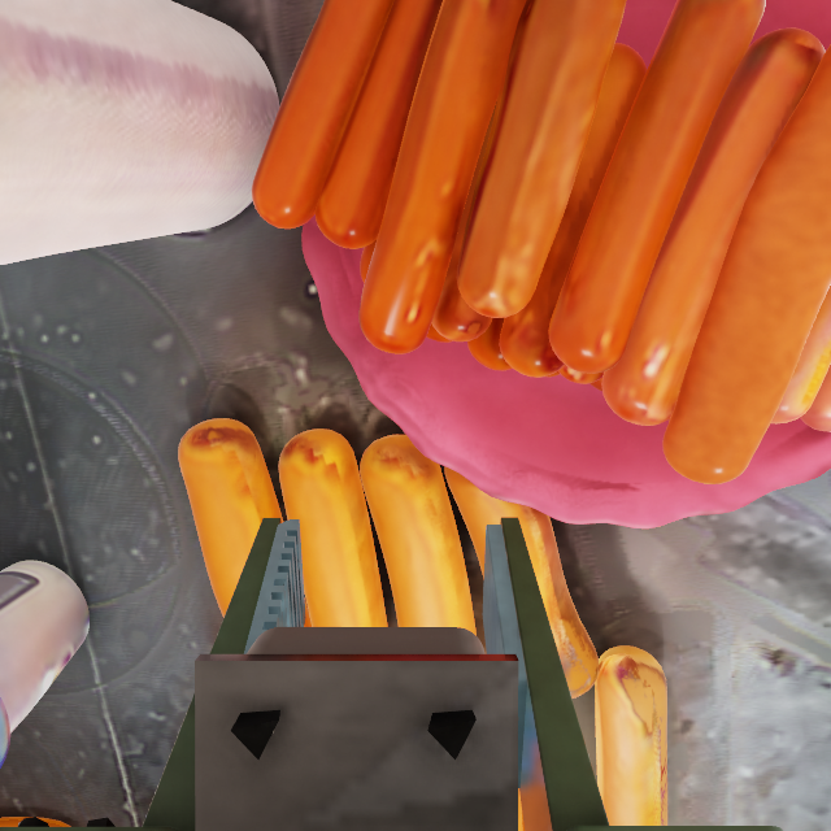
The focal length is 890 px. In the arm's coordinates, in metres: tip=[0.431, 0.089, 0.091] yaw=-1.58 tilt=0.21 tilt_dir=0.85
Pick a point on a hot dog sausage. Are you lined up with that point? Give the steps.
Hot dog sausage: at (749, 357)
Spot straight below the gripper: (472, 375)
Error right in the image: about 0.086 m
Error up in the image: about 0.025 m
Image right, in the arm's axes = (cos(yaw), sin(yaw)) = (cos(-1.58), sin(-1.58)) = (-0.009, -1.000)
Image up, in the arm's axes = (-sin(yaw), cos(yaw)) = (1.000, -0.009)
Move = error right * image right + error up * image up = 0.086 * (-0.009, -1.000) + 0.025 * (1.000, -0.009) = (0.024, -0.086) m
New position = tip + move = (0.431, 0.089) + (0.024, -0.086) = (0.455, 0.003) m
Distance to move = sqrt(0.024^2 + (-0.086)^2) = 0.089 m
Lined up (within 0.02 m)? 0.089 >= 0.02, so no
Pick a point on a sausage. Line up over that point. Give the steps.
Sausage: at (588, 288)
Spot straight below the gripper: (472, 375)
Error right in the image: about 0.040 m
Error up in the image: about 0.043 m
Image right, in the arm's axes = (cos(yaw), sin(yaw)) = (cos(-1.58), sin(-1.58)) = (-0.009, -1.000)
Image up, in the arm's axes = (-sin(yaw), cos(yaw)) = (1.000, -0.009)
Move = error right * image right + error up * image up = 0.040 * (-0.009, -1.000) + 0.043 * (1.000, -0.009) = (0.043, -0.040) m
New position = tip + move = (0.431, 0.089) + (0.043, -0.040) = (0.474, 0.049) m
Distance to move = sqrt(0.043^2 + (-0.040)^2) = 0.059 m
Lined up before moving (within 0.02 m)? 0.059 >= 0.02, so no
